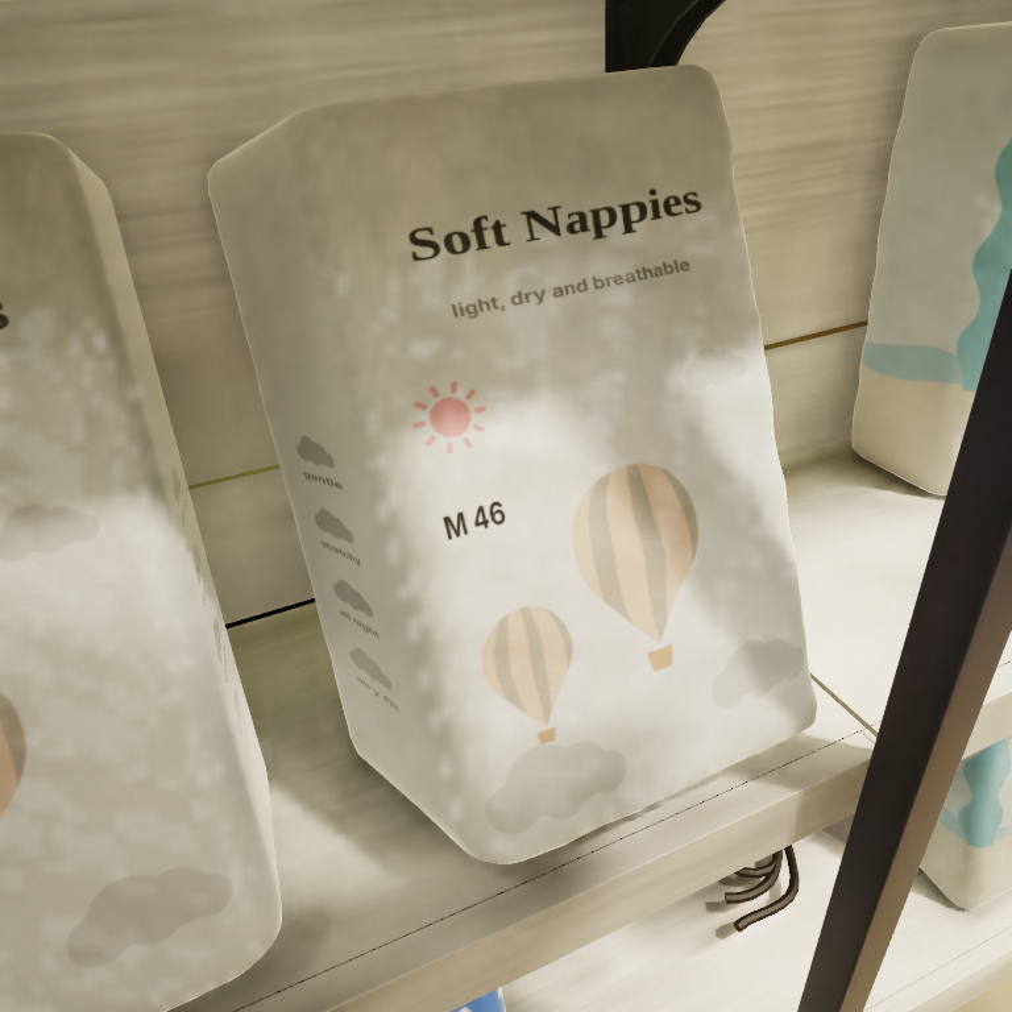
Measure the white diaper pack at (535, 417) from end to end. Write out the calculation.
True size ~ 34.2 cm
Endpoints: (451, 89), (636, 811)
Size in the image = sqrt((636 - 451)**2 + (811 - 89)**2) = 745 px
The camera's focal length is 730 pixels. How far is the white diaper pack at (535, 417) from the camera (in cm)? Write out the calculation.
Distance from the camera = focal length * true size / size in the image = 730 * 34.2 / 745 = 33.5 cm
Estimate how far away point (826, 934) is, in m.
0.50
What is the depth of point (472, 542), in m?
0.33
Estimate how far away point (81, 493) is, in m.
0.28
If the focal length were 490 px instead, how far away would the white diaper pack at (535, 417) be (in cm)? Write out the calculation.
Distance from the camera = focal length * true size / size in the image = 490 * 34.2 / 745 = 22.5 cm
